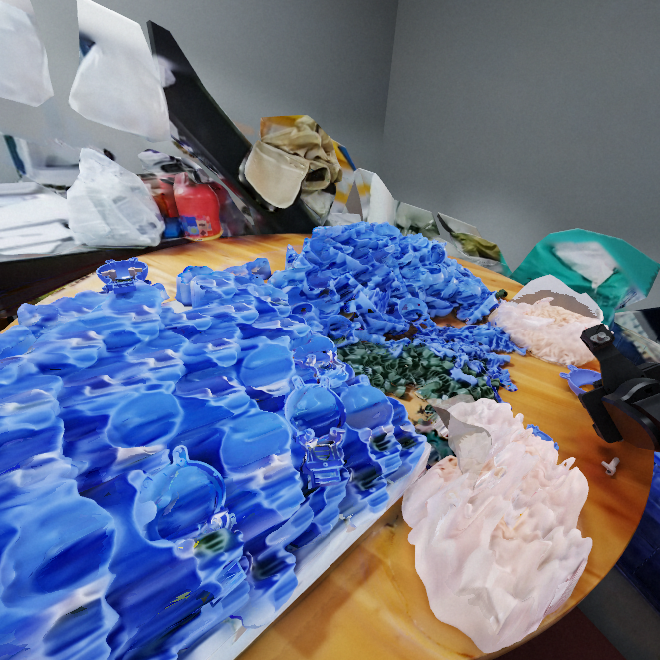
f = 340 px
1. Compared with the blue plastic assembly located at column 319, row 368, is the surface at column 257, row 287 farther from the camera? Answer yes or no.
Yes
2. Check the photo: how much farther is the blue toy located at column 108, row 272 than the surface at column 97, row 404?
13.7cm
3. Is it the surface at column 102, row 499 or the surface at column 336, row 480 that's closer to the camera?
The surface at column 102, row 499
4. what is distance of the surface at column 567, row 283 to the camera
109.8cm
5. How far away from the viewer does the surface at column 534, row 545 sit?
28.1cm
